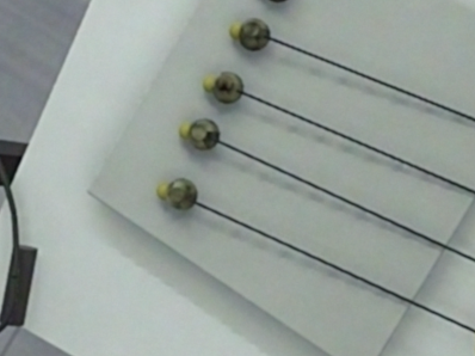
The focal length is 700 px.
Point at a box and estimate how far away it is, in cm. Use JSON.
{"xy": [334, 148], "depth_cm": 36.5}
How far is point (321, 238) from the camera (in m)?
0.361
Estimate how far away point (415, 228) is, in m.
0.350
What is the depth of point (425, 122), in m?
0.355
